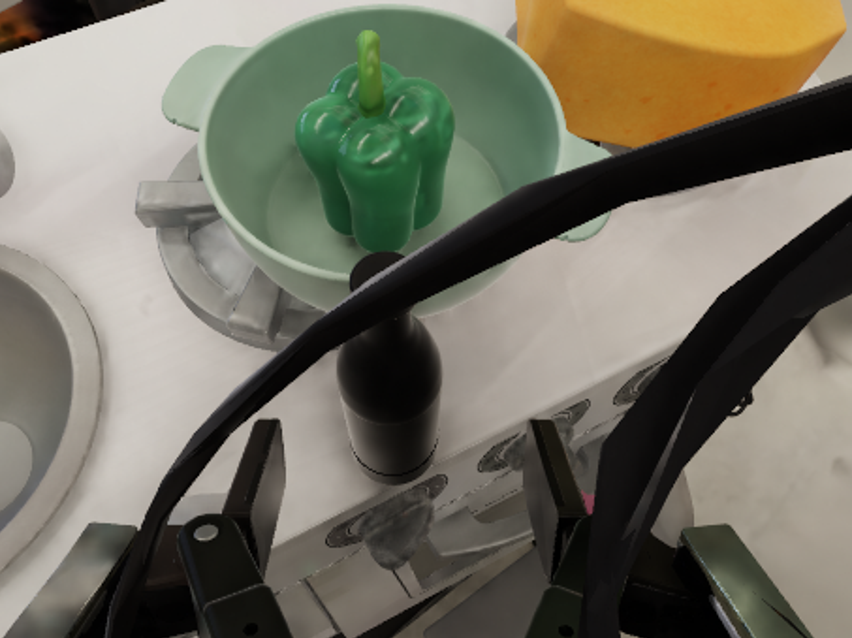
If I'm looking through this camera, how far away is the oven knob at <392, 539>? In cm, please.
Somewhere near 28.4 cm.
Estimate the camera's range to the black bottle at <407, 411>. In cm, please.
It's about 19.3 cm away.
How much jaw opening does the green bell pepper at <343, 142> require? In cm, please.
Approximately 5.6 cm.
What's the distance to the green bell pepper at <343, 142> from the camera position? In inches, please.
Roughly 8.1 in from the viewpoint.
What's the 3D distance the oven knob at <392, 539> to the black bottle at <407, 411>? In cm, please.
Best guess: 10.9 cm.
